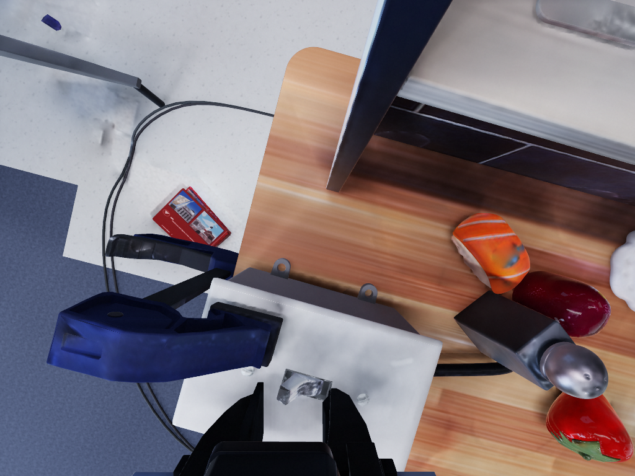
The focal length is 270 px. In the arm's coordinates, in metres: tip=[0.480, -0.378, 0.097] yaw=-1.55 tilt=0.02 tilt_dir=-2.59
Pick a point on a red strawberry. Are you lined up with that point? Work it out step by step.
Red strawberry: pixel (567, 416)
Spot straight below the gripper: (295, 401)
Error right in the image ≈ 0.176 m
Error up in the image ≈ -0.039 m
Image right, in the arm's axes = (cos(yaw), sin(yaw)) = (cos(-1.55), sin(-1.55)) = (0.021, -1.000)
Image up, in the arm's axes = (-sin(yaw), cos(yaw)) = (1.000, 0.021)
Move = error right × image right + error up × image up = 0.176 × (0.021, -1.000) + (-0.039) × (1.000, 0.021) = (-0.035, -0.177) m
Target = tip + move = (0.480, -0.378) + (-0.035, -0.177) = (0.445, -0.555) m
Distance to move = √((-0.035)² + (-0.177)²) = 0.180 m
Lined up (within 0.02 m)? 0.180 ≥ 0.02, so no
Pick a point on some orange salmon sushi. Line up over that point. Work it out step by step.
Orange salmon sushi: pixel (498, 255)
Spot straight below the gripper: (295, 401)
Error right in the image ≈ 0.126 m
Error up in the image ≈ 0.068 m
Image right, in the arm's axes = (cos(yaw), sin(yaw)) = (cos(-1.55), sin(-1.55)) = (0.021, -1.000)
Image up, in the arm's axes = (-sin(yaw), cos(yaw)) = (1.000, 0.021)
Move = error right × image right + error up × image up = 0.126 × (0.021, -1.000) + 0.068 × (1.000, 0.021) = (0.071, -0.125) m
Target = tip + move = (0.480, -0.378) + (0.071, -0.125) = (0.551, -0.503) m
Distance to move = √(0.071² + (-0.125)²) = 0.144 m
Already lined up (within 0.02 m)? 0.144 ≥ 0.02, so no
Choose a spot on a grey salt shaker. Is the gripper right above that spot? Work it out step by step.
Grey salt shaker: pixel (550, 359)
Spot straight below the gripper: (295, 401)
Error right in the image ≈ 0.125 m
Error up in the image ≈ 0.022 m
Image right, in the arm's axes = (cos(yaw), sin(yaw)) = (cos(-1.55), sin(-1.55)) = (0.021, -1.000)
Image up, in the arm's axes = (-sin(yaw), cos(yaw)) = (1.000, 0.021)
Move = error right × image right + error up × image up = 0.125 × (0.021, -1.000) + 0.022 × (1.000, 0.021) = (0.025, -0.125) m
Target = tip + move = (0.480, -0.378) + (0.025, -0.125) = (0.505, -0.503) m
Distance to move = √(0.025² + (-0.125)²) = 0.127 m
Lined up (within 0.02 m)? 0.127 ≥ 0.02, so no
